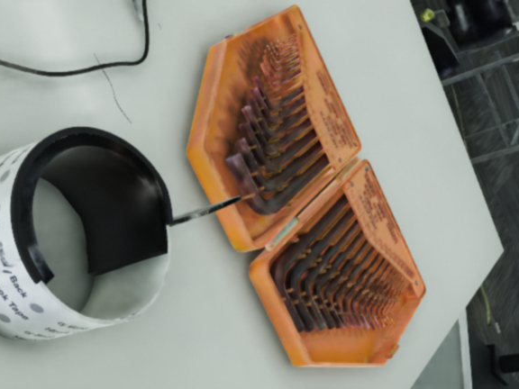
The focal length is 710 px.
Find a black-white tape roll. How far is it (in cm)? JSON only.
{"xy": [131, 253], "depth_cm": 34.9}
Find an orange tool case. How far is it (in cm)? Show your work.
Pixel: (284, 143)
Edges: (224, 39), (372, 366)
Size in the image = √((372 - 224)² + (366 - 39)²) = 359 px
Physical size ≈ 27.1 cm
Distance = focal length × physical size / size in the image = 710 × 27.1 / 359 = 53.6 cm
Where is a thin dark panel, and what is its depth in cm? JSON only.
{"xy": [219, 204], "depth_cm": 37.5}
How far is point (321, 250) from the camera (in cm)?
51.6
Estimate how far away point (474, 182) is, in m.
0.835
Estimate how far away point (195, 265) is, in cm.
43.1
